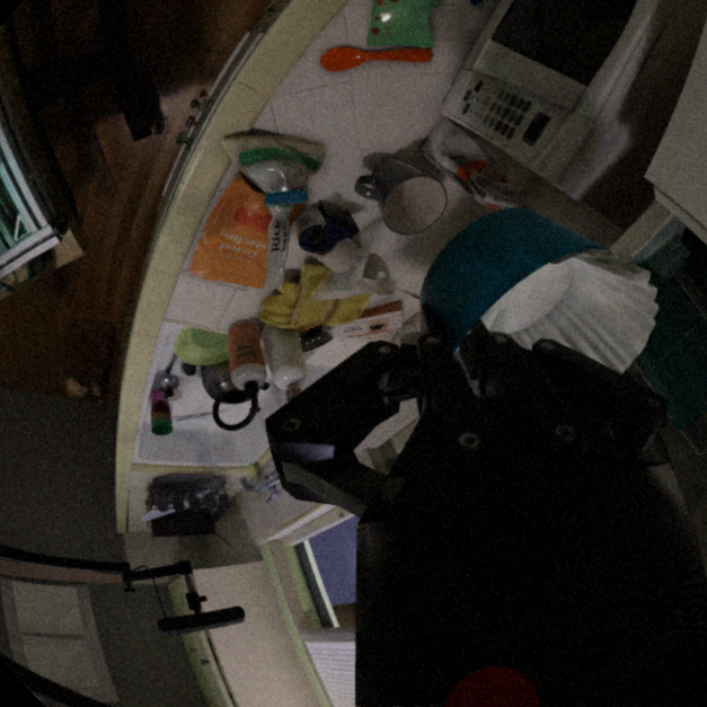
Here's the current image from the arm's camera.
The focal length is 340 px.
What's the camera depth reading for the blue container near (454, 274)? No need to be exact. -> about 14 cm
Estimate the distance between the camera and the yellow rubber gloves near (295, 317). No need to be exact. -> about 61 cm
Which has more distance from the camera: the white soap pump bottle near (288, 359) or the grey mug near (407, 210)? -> the white soap pump bottle
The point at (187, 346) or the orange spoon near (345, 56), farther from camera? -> the point at (187, 346)
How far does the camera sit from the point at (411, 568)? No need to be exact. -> about 5 cm
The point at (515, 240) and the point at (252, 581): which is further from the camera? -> the point at (252, 581)
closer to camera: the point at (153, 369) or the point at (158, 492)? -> the point at (153, 369)
